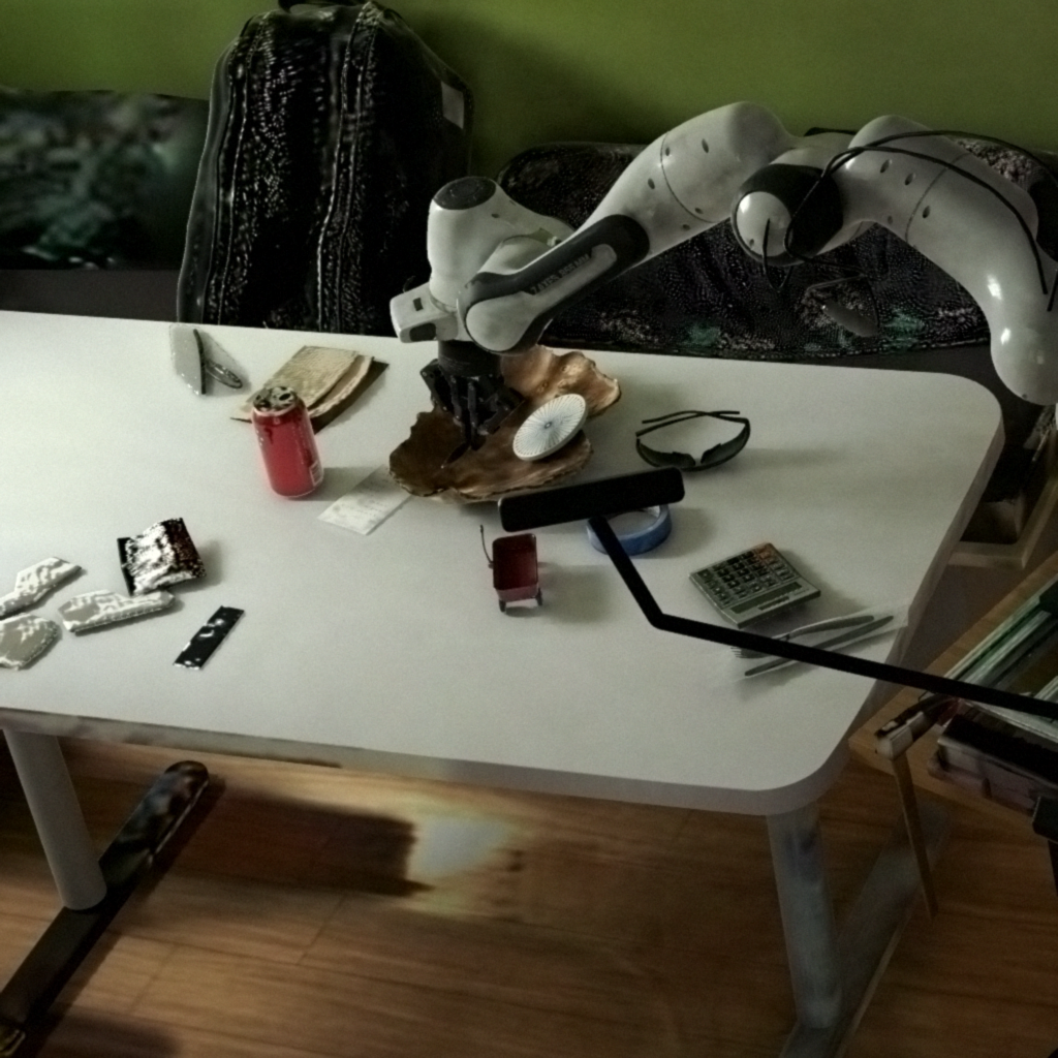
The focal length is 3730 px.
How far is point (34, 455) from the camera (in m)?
4.593
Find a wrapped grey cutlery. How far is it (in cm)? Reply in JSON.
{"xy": [837, 627], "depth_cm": 398.7}
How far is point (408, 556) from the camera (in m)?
4.269
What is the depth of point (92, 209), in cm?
527.2
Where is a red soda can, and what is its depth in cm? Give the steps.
Position in the image: (285, 456)
Edge pixels: (272, 387), (301, 495)
Apparent size = sqrt((301 - 272)**2 + (495 - 387)**2) = 112 px
Real size ~ 13.2 cm
Distance = focal length * real size / apparent size = 3730 * 13.2 / 112 = 439.6 cm
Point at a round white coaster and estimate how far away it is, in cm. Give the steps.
Position in the image: (566, 412)
Edge pixels: (517, 455), (584, 398)
Apparent size = sqrt((584 - 517)**2 + (455 - 398)**2) = 88 px
Real size ~ 10.3 cm
Distance = focal length * real size / apparent size = 3730 * 10.3 / 88 = 436.6 cm
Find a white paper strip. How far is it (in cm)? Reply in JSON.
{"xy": [364, 506], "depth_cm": 436.4}
